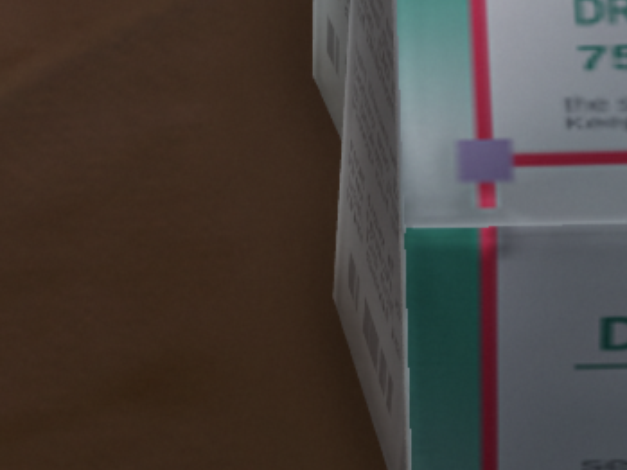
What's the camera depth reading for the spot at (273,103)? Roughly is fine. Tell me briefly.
Somewhere near 54cm.
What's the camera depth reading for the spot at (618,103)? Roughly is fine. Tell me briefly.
Somewhere near 40cm.
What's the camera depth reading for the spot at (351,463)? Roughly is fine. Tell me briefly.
Somewhere near 51cm.
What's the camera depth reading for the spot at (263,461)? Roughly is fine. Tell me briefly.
Somewhere near 51cm.
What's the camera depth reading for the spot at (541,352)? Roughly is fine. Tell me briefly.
Somewhere near 41cm.
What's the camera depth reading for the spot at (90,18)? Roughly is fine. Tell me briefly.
Somewhere near 55cm.
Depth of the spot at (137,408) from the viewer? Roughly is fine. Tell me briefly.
Estimated at 52cm.
